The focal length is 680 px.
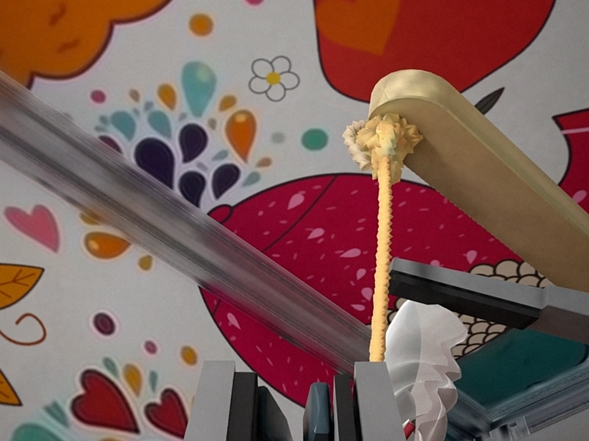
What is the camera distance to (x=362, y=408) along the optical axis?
0.082 metres

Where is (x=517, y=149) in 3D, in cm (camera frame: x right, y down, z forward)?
(7.4, -2.3, 22.5)

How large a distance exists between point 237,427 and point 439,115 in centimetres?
14.5

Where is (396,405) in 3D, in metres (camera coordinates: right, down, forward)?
(0.012, 0.023, 0.082)

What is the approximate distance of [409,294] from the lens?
0.208m

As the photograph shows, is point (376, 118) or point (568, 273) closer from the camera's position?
point (376, 118)

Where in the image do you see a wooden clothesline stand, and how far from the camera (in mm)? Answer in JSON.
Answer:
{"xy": [437, 113], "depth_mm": 203}

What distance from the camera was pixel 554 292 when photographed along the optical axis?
7.85 inches

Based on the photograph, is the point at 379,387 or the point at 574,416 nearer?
the point at 379,387

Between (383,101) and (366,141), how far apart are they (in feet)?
0.044

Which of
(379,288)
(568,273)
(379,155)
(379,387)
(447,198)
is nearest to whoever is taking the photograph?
(379,387)

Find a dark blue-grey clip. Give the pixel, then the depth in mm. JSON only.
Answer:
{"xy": [321, 418], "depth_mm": 87}

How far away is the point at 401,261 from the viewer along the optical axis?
0.667ft

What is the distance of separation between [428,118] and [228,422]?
145mm

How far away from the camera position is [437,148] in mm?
216

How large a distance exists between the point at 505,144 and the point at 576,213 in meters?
0.044

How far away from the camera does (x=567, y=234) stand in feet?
0.797

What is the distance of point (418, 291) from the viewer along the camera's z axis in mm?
205

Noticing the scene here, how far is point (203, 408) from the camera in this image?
0.082 meters
